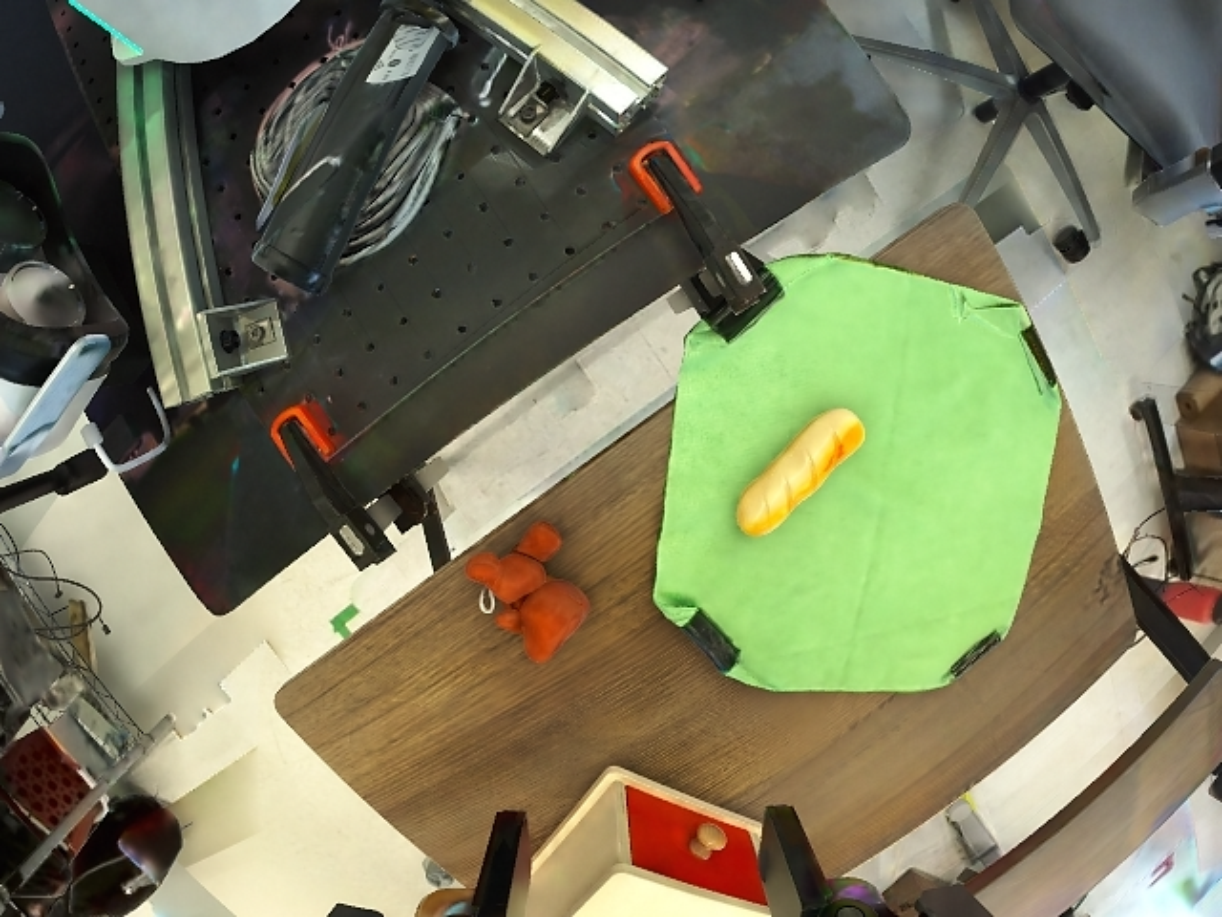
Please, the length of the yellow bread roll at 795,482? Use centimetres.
9.8

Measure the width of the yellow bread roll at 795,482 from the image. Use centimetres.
3.1

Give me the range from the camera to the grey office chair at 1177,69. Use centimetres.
49.0

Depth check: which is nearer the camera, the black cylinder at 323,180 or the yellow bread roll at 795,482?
black cylinder

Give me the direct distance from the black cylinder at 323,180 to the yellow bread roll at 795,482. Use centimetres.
31.5

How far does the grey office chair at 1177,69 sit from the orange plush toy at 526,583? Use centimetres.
103.4

